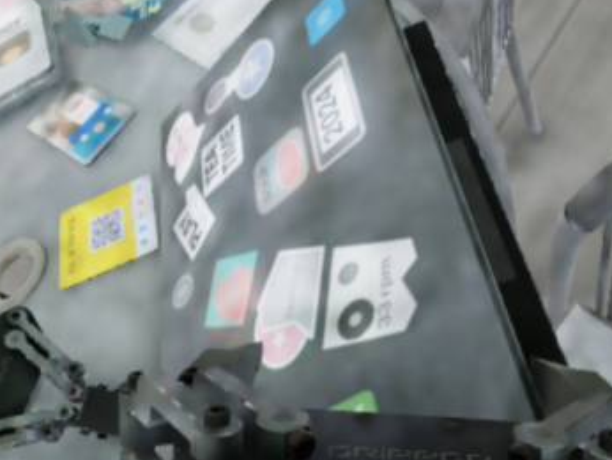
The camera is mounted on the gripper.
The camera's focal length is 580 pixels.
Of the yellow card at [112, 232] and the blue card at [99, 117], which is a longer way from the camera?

The blue card.

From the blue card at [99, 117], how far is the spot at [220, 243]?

0.273 m.

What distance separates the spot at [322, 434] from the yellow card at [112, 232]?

0.405 m.

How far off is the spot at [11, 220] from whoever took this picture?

0.553 m.

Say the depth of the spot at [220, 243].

0.374 m.

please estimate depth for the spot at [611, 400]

0.130 m.

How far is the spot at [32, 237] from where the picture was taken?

0.530 m.

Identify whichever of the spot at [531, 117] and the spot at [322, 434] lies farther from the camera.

The spot at [531, 117].

